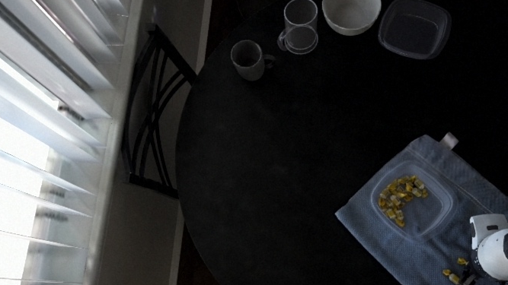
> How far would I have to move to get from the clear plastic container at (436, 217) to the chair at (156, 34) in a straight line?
The distance is about 0.89 m.
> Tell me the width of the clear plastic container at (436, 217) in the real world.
That'd be about 0.18 m.
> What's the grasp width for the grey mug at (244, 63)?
Roughly 0.11 m.
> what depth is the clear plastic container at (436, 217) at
Close to 1.24 m.
